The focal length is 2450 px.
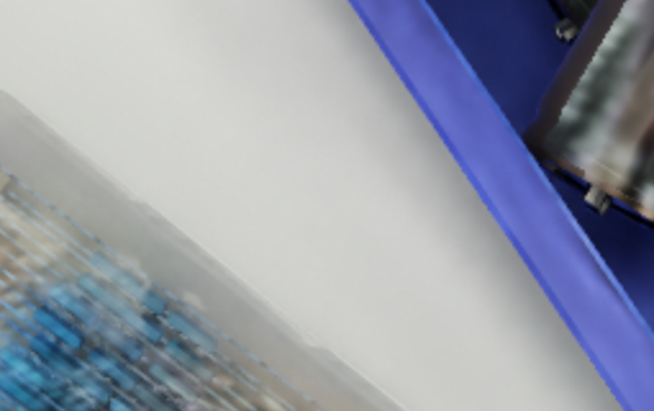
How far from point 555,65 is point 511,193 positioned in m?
0.060

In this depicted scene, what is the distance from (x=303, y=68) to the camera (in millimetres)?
391

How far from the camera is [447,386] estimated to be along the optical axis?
383mm

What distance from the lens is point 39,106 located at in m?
0.396

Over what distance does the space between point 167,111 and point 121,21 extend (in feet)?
0.055

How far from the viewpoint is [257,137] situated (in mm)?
391

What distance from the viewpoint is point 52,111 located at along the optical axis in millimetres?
396

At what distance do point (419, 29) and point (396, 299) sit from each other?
67 mm

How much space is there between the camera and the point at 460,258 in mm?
385

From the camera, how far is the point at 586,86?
13.03 inches

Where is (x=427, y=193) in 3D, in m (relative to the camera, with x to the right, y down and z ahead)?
(0.016, -0.002, 0.386)

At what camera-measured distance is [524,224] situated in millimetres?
326

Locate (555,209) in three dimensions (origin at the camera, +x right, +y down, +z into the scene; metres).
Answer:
(0.030, 0.001, 0.326)

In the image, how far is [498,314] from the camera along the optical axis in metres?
0.383

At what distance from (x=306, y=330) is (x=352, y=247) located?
0.049ft

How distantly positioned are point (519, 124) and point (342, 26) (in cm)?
3.3

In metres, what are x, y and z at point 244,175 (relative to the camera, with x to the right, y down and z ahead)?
(-0.013, -0.005, 0.391)
